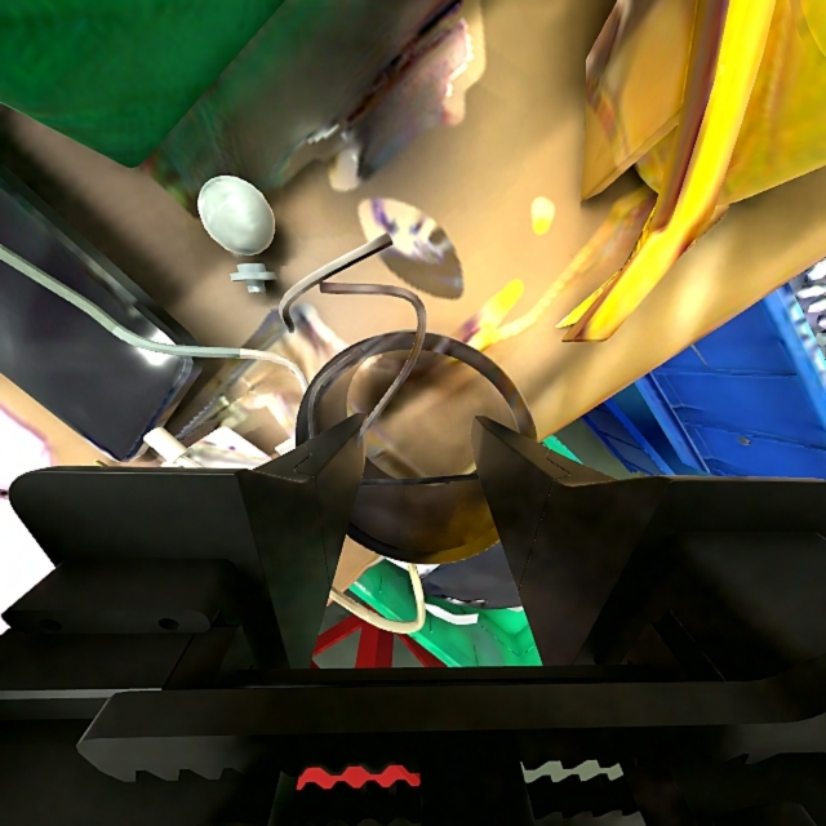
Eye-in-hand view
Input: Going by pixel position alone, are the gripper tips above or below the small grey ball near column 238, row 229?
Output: below
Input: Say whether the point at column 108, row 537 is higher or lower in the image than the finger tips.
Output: lower
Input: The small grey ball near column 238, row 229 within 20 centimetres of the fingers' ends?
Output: yes
